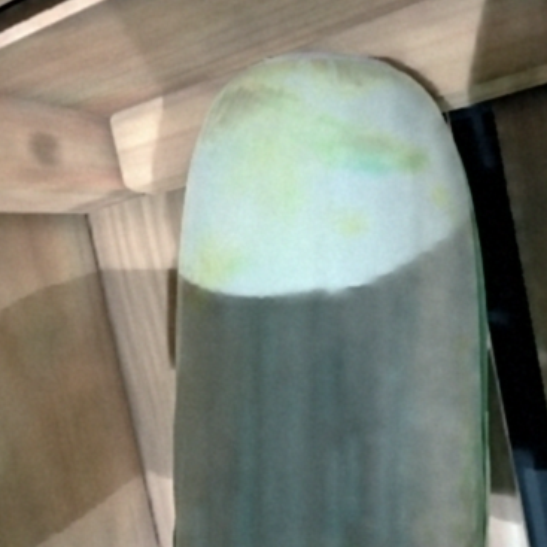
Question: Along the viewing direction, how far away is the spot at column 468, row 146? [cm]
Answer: About 17 centimeters from the camera.

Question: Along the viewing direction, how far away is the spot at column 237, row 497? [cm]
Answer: About 10 centimeters from the camera.

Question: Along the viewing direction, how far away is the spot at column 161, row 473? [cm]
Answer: About 21 centimeters from the camera.

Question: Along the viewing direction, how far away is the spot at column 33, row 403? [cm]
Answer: About 18 centimeters from the camera.

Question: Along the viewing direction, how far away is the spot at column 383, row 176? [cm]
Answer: About 10 centimeters from the camera.

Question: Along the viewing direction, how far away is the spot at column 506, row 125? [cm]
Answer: About 14 centimeters from the camera.

